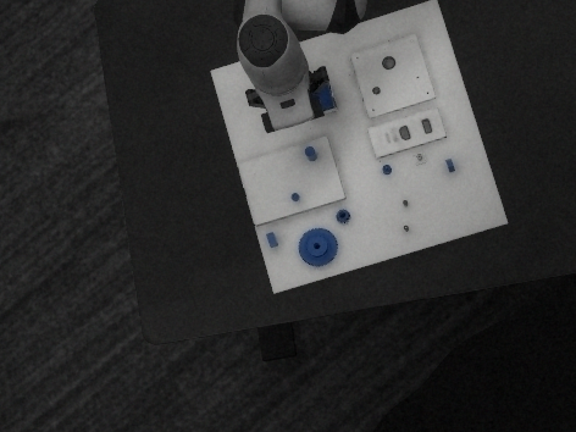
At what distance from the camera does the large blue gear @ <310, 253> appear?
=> 2.38 m.
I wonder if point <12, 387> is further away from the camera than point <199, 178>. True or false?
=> True.
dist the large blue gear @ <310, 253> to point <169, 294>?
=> 0.24 m.
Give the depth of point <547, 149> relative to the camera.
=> 2.39 m.
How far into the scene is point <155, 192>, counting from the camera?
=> 2.46 m.
